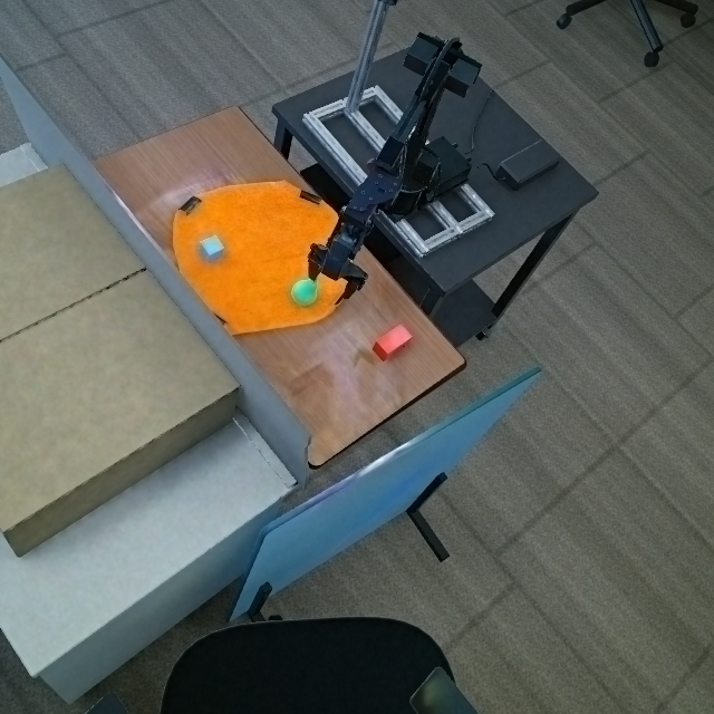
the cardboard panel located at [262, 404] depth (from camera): 113 centimetres
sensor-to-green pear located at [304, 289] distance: 127 centimetres
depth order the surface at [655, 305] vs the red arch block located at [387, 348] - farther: The surface at [655, 305]
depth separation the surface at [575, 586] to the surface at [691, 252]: 65 centimetres
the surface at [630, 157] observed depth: 272 centimetres
